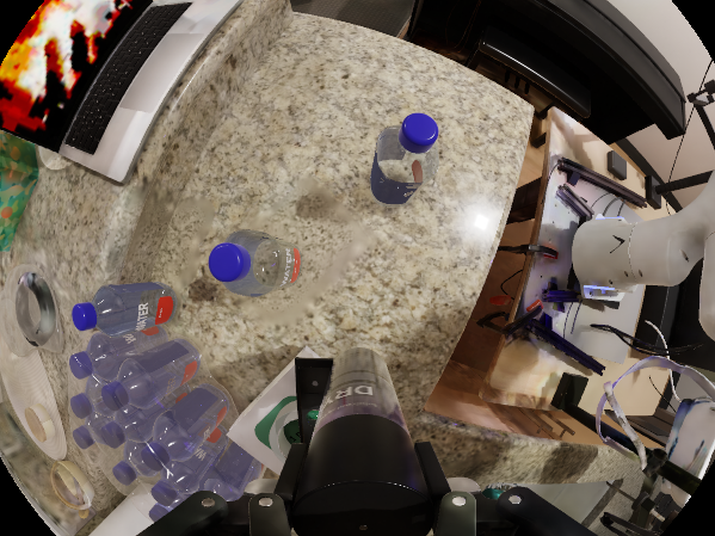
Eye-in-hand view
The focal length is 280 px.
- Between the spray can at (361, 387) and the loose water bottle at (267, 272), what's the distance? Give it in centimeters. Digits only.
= 13.4
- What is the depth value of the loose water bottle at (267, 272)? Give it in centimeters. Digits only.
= 23.7
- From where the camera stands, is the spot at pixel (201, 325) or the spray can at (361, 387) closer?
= spray can at (361, 387)
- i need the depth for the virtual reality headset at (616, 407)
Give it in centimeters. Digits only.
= 29.9
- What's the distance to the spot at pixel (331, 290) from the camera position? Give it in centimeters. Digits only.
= 37.6
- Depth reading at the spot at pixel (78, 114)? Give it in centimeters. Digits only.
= 23.5
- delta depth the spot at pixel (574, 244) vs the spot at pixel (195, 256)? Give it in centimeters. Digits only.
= 7.0
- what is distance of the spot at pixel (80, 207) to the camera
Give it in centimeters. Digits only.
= 25.0
